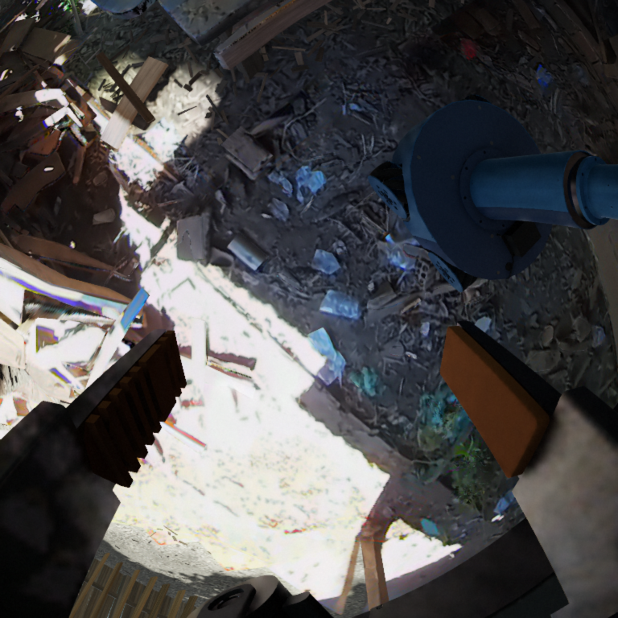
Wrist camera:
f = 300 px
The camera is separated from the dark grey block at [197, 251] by 101.2 centimeters.
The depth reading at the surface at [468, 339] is 6.2 centimeters.
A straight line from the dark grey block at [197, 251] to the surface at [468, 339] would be 106.5 centimeters long.
